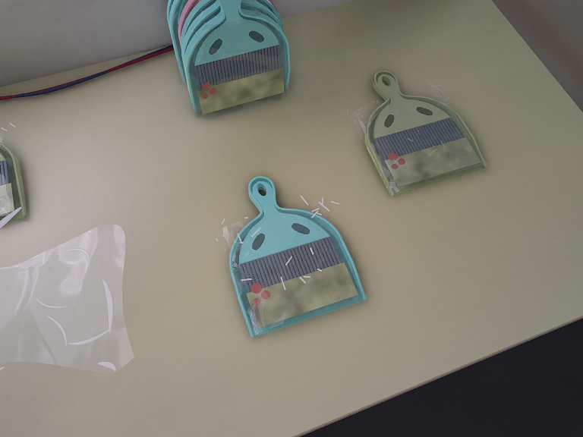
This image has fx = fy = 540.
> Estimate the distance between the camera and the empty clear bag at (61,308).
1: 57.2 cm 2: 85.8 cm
1: 57.2 cm
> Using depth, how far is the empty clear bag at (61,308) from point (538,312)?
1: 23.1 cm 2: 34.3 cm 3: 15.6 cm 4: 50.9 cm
4: 50.9 cm
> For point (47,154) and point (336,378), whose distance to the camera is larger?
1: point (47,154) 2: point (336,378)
1: point (47,154)
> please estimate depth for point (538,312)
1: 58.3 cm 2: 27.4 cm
1: 58.3 cm
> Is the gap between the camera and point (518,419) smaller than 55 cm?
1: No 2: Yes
1: No
